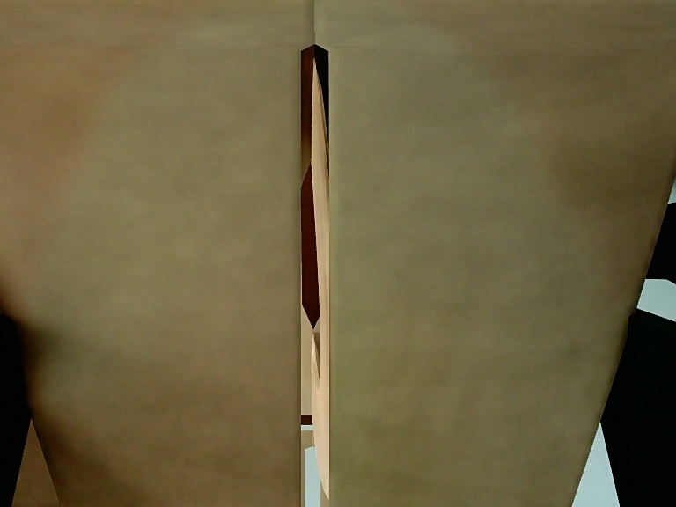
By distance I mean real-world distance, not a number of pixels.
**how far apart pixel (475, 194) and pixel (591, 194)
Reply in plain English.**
Measured in 3D, the distance from pixel (475, 194) to pixel (591, 194) is 1.3cm.

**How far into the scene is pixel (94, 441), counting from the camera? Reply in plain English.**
In this image, the depth of pixel (94, 441) is roughly 10.8cm.

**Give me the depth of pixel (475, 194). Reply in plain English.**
The camera sees pixel (475, 194) at a depth of 10.7cm.

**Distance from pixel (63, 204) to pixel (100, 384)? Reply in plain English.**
From pixel (100, 384) to pixel (63, 204) it is 2.1cm.

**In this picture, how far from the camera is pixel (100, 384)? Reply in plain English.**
Looking through the camera, pixel (100, 384) is about 10.7cm away.

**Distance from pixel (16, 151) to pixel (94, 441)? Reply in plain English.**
The vector from pixel (94, 441) to pixel (16, 151) has a length of 3.5cm.

